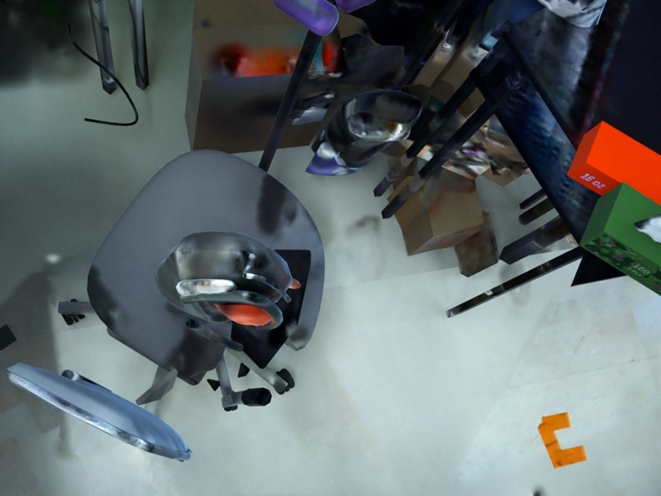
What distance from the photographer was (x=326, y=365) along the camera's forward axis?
7.174 ft

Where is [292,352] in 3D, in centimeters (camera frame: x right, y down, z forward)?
(-11.4, 31.2, 217.4)

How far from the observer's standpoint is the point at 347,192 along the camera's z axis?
235.4 cm

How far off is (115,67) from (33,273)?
698mm

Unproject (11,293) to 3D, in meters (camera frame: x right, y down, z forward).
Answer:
(-0.894, 0.127, 2.035)

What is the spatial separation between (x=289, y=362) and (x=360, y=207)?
555 millimetres

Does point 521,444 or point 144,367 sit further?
point 521,444

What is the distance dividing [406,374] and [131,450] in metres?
0.835

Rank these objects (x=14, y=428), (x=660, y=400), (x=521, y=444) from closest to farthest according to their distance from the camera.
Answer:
(x=14, y=428) → (x=521, y=444) → (x=660, y=400)

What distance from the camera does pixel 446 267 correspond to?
2.365 m

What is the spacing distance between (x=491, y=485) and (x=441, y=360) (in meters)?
0.401

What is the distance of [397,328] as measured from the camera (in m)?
2.270

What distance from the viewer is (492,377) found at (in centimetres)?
230.0

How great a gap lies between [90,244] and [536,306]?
1.426 metres

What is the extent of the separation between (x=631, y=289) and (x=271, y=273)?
165.2cm

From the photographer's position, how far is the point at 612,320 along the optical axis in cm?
245.4

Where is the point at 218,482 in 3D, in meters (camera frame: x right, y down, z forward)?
(-0.312, 0.655, 2.027)

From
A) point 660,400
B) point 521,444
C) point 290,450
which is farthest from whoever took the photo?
point 660,400

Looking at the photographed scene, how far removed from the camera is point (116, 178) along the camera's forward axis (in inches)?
86.26

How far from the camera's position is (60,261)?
6.852ft

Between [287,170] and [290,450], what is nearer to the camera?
[290,450]

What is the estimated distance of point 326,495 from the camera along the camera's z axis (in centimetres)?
208.5

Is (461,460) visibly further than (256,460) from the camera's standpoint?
Yes
